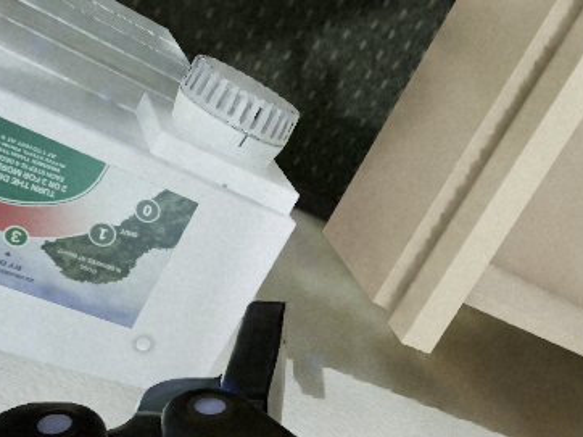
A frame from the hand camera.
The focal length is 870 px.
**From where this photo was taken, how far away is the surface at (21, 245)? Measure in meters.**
0.398

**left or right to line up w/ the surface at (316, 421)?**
left

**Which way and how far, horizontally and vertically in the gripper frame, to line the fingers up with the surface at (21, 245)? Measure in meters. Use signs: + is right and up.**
(-0.187, -0.059)

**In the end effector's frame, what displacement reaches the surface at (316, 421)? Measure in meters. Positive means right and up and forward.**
(-0.060, -0.206, 0.309)

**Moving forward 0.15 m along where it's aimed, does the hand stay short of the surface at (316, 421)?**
yes

